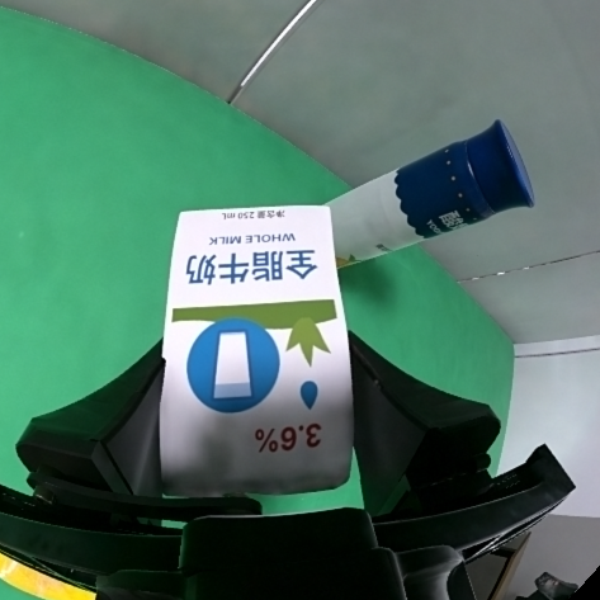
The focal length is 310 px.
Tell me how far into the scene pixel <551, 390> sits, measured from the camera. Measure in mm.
around 597 millimeters
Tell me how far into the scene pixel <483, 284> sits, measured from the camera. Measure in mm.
around 422 millimeters
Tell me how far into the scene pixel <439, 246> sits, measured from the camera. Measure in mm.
around 363 millimeters
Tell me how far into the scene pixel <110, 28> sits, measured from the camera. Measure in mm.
around 142 millimeters
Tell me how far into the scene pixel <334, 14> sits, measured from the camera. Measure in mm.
around 134 millimeters
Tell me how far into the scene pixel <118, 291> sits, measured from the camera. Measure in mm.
around 158 millimeters
